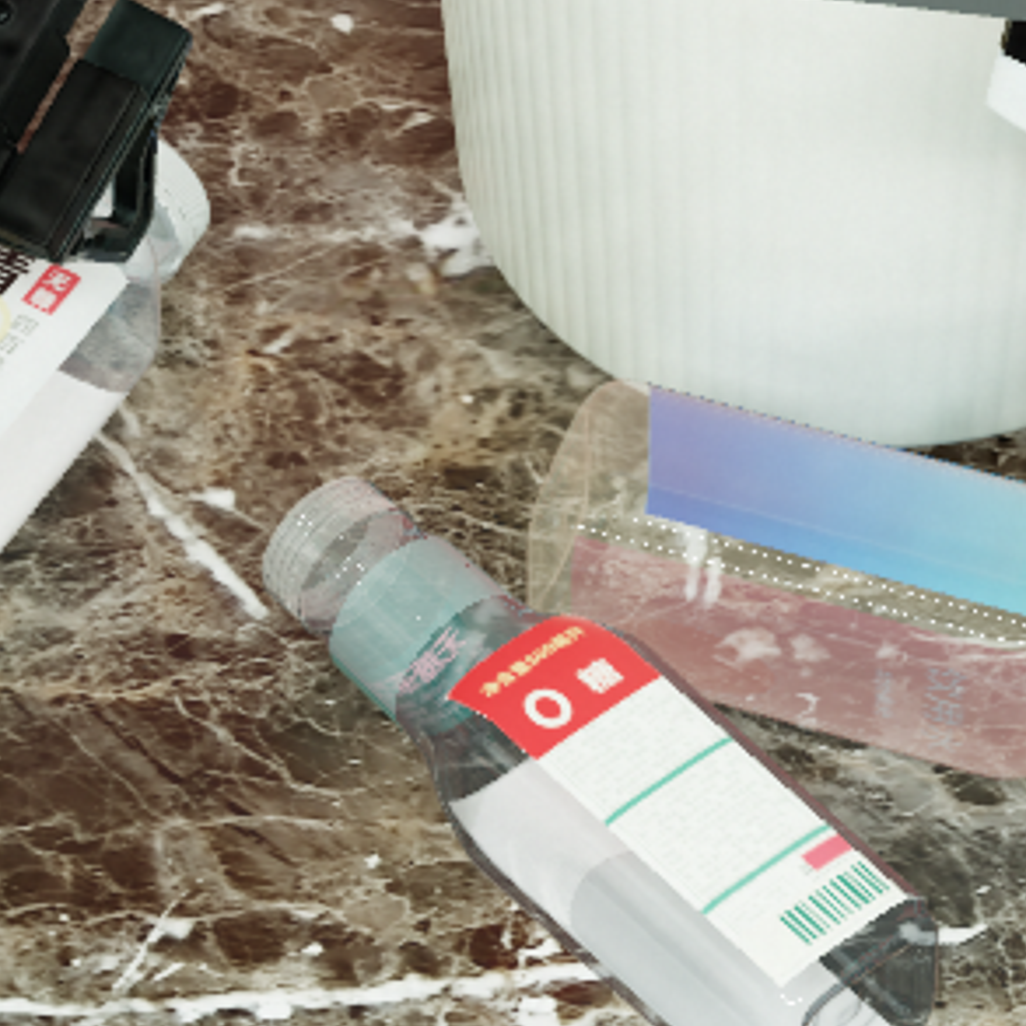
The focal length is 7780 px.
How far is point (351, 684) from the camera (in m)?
1.957
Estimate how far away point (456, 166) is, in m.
2.074
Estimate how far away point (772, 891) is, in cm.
184.2
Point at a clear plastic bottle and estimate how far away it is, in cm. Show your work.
Pixel: (733, 527)
Edges: (814, 731), (891, 448)
Size in pixels = sqrt((891 - 814)**2 + (731 - 448)**2) = 293 px
True size ~ 7.3 cm
Depth = focal length * true size / size in pixels = 7780 * 7.3 / 293 = 193.8 cm
